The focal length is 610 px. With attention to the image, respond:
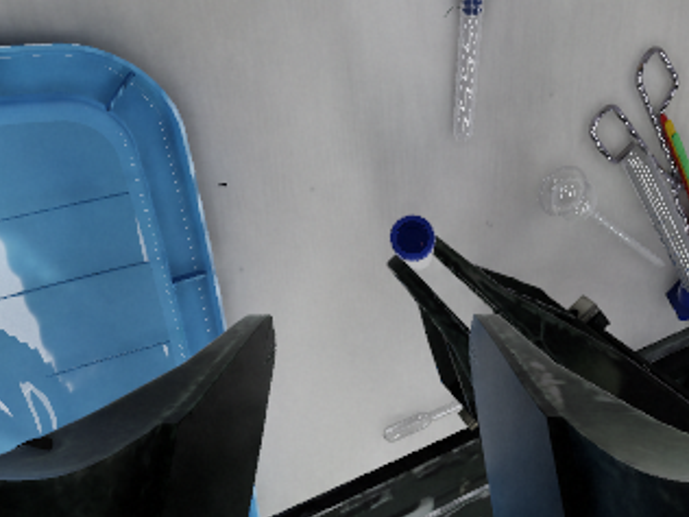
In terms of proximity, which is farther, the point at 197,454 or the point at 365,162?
the point at 365,162

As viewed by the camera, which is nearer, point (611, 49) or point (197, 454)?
point (197, 454)

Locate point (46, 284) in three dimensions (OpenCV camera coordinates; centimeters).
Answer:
(-13.6, 1.3, 28.6)

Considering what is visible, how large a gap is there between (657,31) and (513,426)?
1.315 feet

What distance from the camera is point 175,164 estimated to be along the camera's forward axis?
299mm

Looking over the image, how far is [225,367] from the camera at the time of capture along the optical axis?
107 mm

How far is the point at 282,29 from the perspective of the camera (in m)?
0.302

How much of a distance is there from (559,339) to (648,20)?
0.290m

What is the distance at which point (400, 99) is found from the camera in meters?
0.344

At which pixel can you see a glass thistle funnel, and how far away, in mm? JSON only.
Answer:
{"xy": [563, 186], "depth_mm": 421}

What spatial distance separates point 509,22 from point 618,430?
1.076ft

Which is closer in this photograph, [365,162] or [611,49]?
[365,162]

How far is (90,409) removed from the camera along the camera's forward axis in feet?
1.046

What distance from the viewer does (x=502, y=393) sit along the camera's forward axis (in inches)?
4.36

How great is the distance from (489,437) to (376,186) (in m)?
0.246

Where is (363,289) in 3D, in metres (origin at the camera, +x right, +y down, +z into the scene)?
(0.014, 0.021, 0.382)

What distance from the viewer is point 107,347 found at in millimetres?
310

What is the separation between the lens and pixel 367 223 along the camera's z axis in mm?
365
